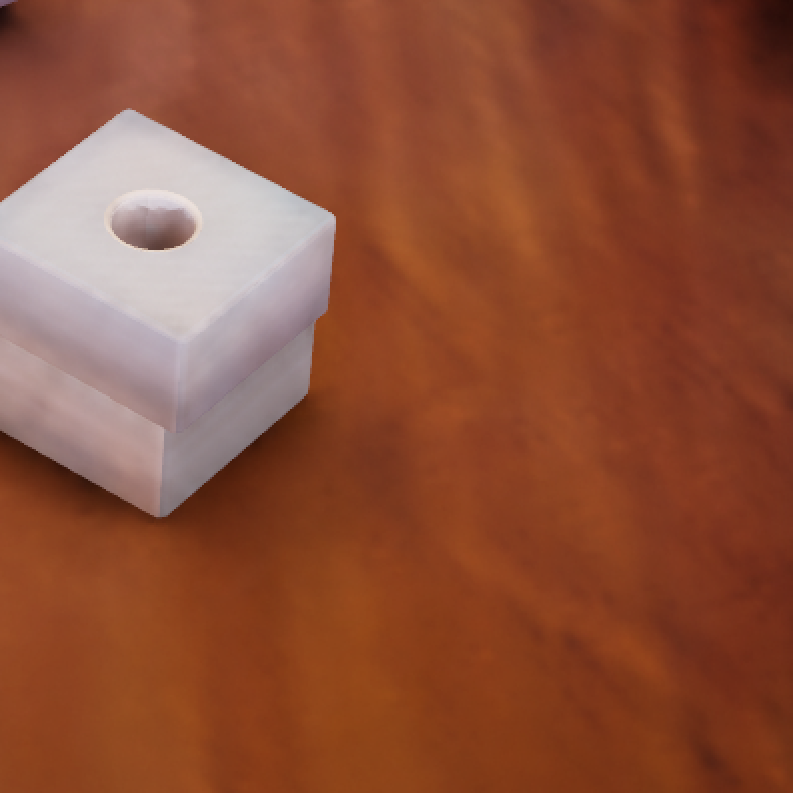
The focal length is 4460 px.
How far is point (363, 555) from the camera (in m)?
0.514
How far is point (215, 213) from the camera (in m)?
0.512
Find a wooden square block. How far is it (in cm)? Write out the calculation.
Pixel: (201, 245)
Edge pixels: (16, 192), (288, 342)
Span in pixels = √((288 − 16)² + (342 − 192)²) = 311 px
Real span ≈ 3.6 cm
Depth = focal length × real span / span in pixels = 4460 × 3.6 / 311 = 51.6 cm
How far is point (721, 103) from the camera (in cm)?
58.2
